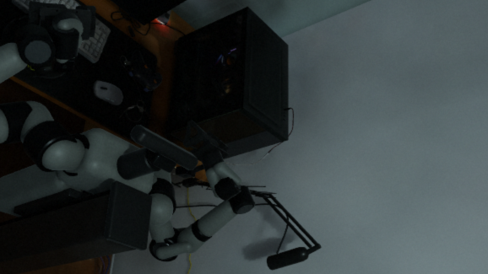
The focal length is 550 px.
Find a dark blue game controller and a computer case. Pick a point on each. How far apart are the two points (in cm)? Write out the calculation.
Dark blue game controller: pixel (140, 73), depth ≈ 196.6 cm
Computer case: pixel (241, 129), depth ≈ 199.4 cm
Difference in the image plane ≈ 41.2 cm
Depth difference = 199.4 - 196.6 = 2.8 cm
Distance = √(difference in the image plane² + depth difference²) = √(41.2² + 2.8²) = 41.3 cm
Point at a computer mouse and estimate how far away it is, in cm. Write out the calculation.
Location: (99, 89)
Edge pixels: (93, 85), (122, 99)
Apparent size = √((122 - 93)² + (99 - 85)²) = 32 px
True size ≈ 10.5 cm
Distance = focal length · true size / apparent size = 550 · 10.5 / 32 = 180.5 cm
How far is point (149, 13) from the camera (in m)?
2.024
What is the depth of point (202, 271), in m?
2.242
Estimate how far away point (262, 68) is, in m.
2.027
